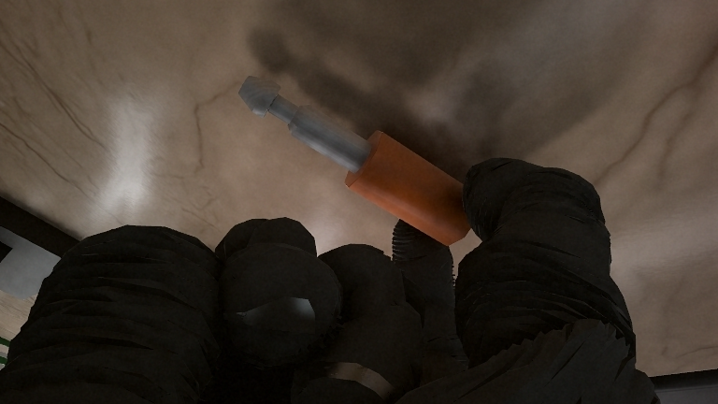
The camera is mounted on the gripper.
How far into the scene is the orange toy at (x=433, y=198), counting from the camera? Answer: 10.9 centimetres
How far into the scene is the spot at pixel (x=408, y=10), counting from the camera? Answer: 8.7 centimetres
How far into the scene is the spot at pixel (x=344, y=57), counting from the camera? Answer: 9.9 centimetres
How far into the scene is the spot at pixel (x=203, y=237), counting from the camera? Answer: 19.5 centimetres
